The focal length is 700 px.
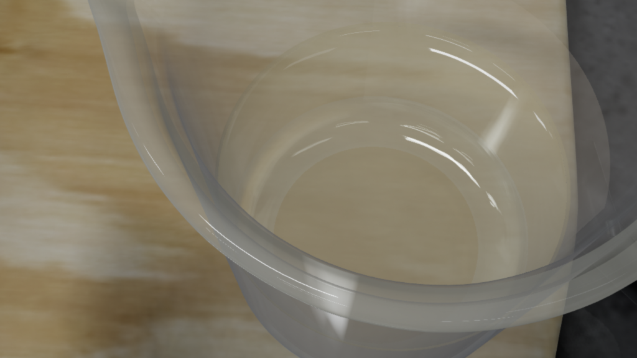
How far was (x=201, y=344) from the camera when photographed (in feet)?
0.340

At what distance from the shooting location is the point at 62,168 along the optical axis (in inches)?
4.50

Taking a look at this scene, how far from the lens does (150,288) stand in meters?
0.107

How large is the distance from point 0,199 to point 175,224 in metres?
0.028

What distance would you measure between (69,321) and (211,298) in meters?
0.021

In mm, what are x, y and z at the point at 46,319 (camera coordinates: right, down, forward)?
(-40, 21, 105)

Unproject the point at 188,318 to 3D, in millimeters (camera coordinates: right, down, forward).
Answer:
(-19, 21, 105)

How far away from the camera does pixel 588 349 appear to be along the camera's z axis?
12.2 cm

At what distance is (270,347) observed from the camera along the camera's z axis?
103 millimetres

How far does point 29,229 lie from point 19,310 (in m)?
0.013

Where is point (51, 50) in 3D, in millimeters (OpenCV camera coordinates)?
(-47, -23, 123)

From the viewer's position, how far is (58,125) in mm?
117

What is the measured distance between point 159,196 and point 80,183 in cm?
1.3

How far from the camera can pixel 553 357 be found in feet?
0.339

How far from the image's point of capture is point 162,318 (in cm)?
10.5

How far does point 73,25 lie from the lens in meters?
0.125

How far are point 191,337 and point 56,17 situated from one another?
0.207ft
